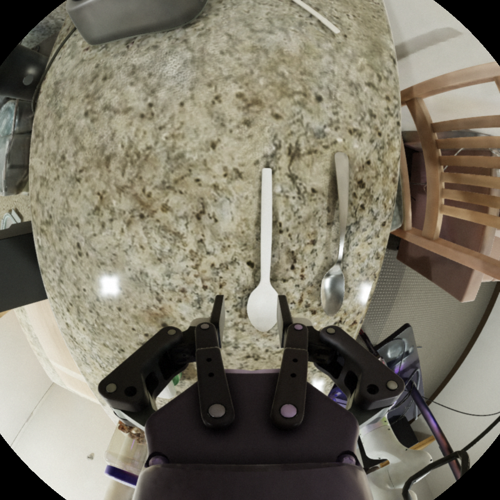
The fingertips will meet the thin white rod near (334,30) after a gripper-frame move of 0.09 metres right, 0.28 metres up and 0.06 metres forward.
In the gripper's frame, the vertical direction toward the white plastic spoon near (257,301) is down.
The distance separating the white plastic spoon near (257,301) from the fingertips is 0.07 metres.
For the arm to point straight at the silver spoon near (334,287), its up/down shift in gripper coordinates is 0.02 metres down.
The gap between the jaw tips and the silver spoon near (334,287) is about 0.12 metres.
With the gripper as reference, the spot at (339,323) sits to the right.
